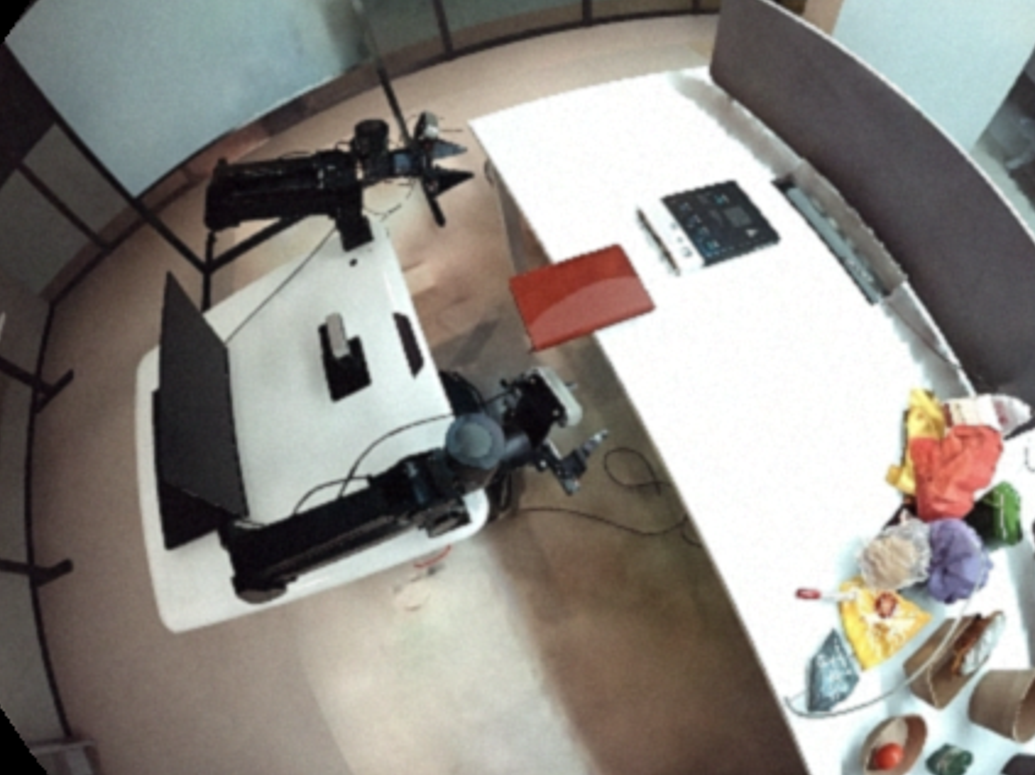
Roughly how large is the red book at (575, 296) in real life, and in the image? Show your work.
Actual span: about 21.8 cm
Edges: (521, 315), (639, 276)
Span in pixels = sqrt((639 - 521)^2 + (315 - 276)^2) = 124 px
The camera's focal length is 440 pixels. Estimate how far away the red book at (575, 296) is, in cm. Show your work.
Distance = focal length * actual span / span in pixels = 440 * 21.8 / 124 = 77.4 cm
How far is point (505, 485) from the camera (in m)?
1.279
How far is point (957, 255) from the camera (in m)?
0.556
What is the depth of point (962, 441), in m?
0.495
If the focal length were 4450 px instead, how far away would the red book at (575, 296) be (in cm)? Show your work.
Distance = focal length * actual span / span in pixels = 4450 * 21.8 / 124 = 782.3 cm
